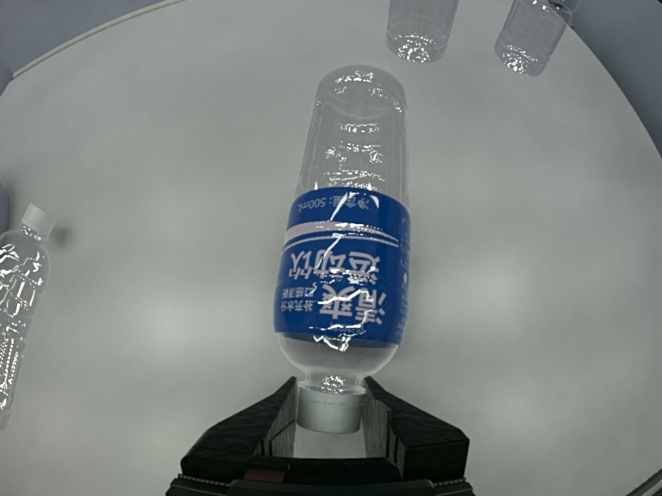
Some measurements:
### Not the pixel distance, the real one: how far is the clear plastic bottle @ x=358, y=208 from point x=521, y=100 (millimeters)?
Roughly 264 mm.

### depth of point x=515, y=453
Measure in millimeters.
Roughly 160 mm.

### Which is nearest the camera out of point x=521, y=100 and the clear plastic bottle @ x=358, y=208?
The clear plastic bottle @ x=358, y=208.

